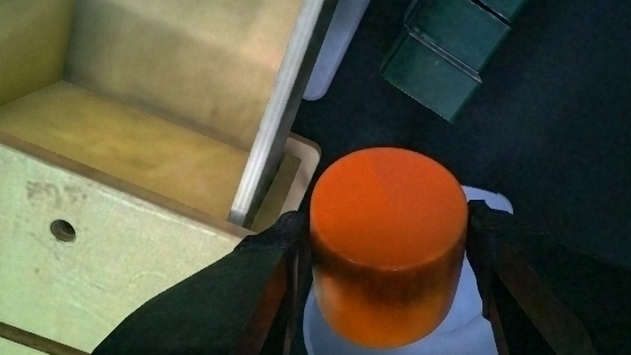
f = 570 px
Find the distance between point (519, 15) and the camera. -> 10.0 in
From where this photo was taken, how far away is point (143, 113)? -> 11.0 in
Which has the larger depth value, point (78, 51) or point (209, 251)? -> point (78, 51)
